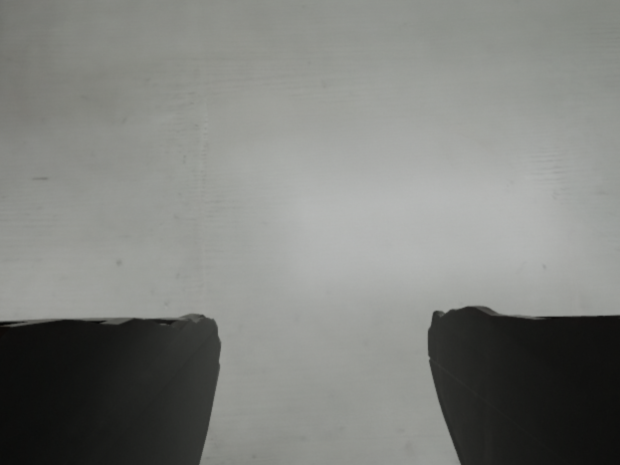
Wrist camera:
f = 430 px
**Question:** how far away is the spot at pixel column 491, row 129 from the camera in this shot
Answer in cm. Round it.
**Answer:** about 29 cm

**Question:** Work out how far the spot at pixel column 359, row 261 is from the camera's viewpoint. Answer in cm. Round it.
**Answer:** about 27 cm

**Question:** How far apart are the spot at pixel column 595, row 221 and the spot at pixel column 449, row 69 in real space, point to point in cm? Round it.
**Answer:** about 14 cm

